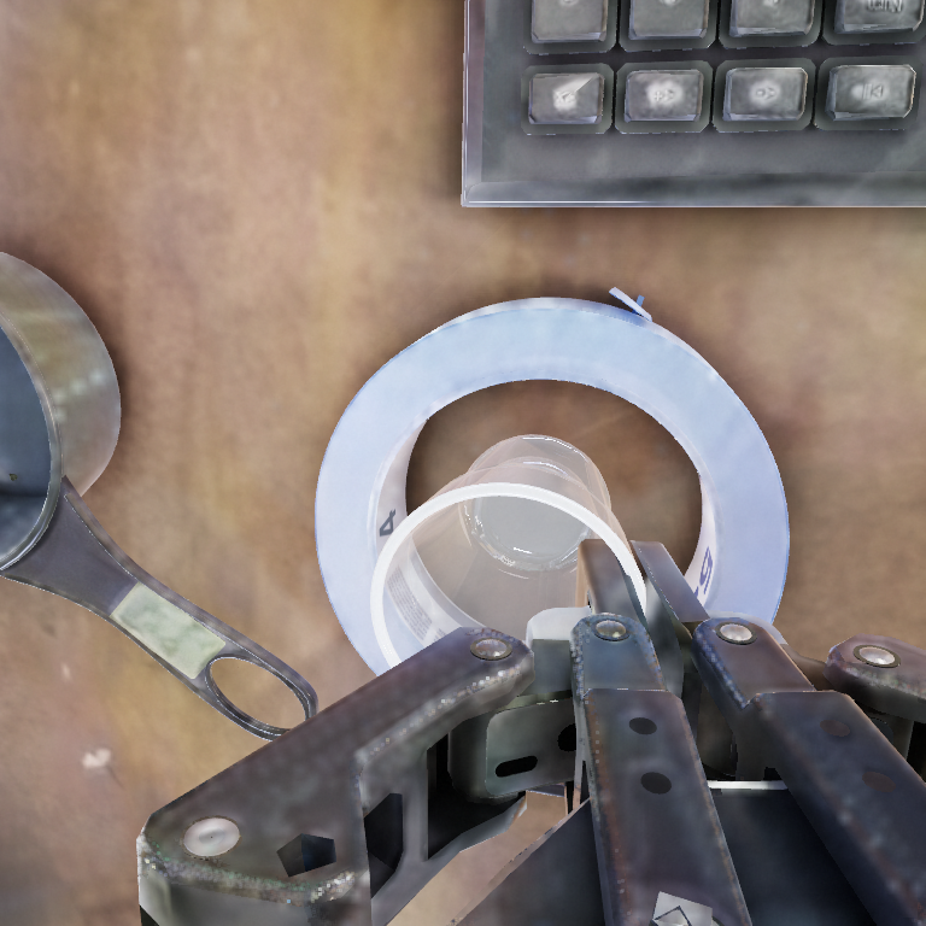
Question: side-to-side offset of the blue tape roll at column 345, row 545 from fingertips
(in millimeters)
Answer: Left 60 millimetres.

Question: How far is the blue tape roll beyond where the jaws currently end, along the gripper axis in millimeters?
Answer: Approx. 25 millimetres.

